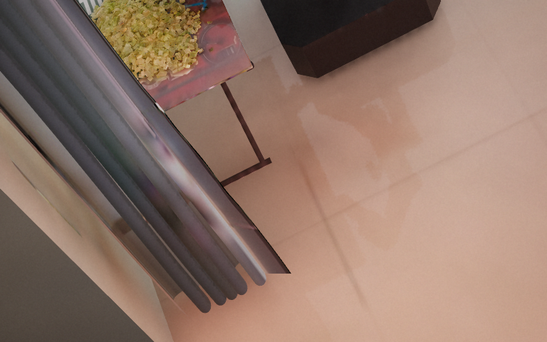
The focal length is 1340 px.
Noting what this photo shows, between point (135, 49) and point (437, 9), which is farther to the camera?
point (437, 9)

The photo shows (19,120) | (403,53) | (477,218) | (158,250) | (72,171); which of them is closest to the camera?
(19,120)

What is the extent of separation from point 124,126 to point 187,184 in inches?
15.01

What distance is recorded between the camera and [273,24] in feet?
16.27

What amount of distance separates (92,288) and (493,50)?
1.79m

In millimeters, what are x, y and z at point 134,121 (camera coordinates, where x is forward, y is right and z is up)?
(3770, -390, 139)

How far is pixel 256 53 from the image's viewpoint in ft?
17.20

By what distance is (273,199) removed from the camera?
4886mm

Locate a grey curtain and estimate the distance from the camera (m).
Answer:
[43, 94], 3.607 m

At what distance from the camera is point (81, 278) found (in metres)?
3.99

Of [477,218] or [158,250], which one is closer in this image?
[158,250]

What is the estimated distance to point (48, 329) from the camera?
13.604 feet

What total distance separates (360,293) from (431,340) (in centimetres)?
31.4

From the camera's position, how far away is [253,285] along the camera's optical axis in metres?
4.74

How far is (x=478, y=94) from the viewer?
4.83m

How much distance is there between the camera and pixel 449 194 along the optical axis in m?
4.67

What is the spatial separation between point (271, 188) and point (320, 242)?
30.9 cm

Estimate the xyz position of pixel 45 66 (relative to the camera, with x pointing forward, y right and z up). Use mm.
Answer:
(3483, -594, 272)
